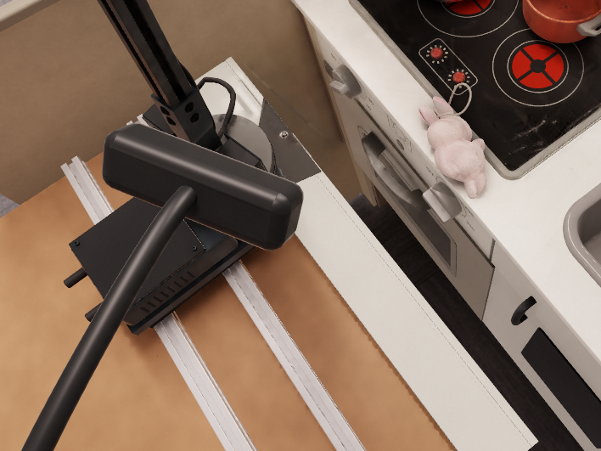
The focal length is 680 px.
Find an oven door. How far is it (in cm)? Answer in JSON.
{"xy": [358, 124], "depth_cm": 88.2}
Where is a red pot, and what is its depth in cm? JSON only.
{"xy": [561, 10], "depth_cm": 68.8}
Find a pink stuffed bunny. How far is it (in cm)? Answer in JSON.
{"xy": [467, 165], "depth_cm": 61.2}
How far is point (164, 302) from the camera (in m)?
0.61
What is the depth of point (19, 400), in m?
0.65
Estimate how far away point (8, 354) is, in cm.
66.3
